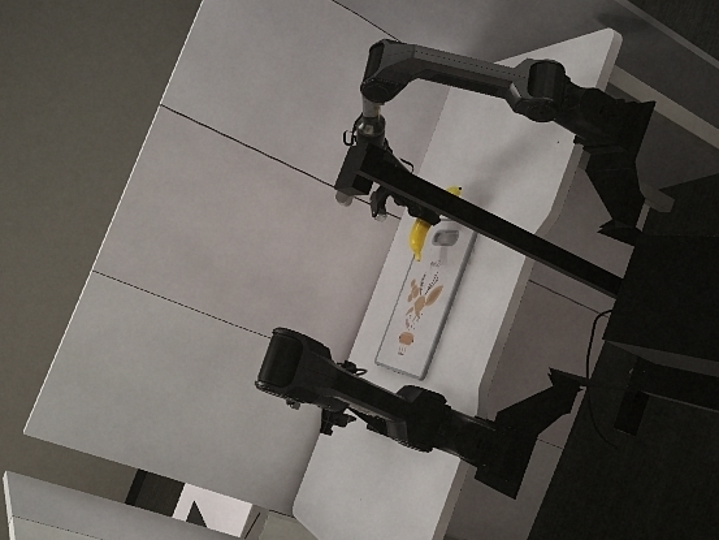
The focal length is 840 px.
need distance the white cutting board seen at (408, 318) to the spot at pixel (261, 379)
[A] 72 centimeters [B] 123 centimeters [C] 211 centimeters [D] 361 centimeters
A

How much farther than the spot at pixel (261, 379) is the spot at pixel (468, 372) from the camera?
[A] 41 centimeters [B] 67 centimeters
A

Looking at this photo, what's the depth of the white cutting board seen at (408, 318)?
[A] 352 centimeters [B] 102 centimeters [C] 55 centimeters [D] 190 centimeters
D

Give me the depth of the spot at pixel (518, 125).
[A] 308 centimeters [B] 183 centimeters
B

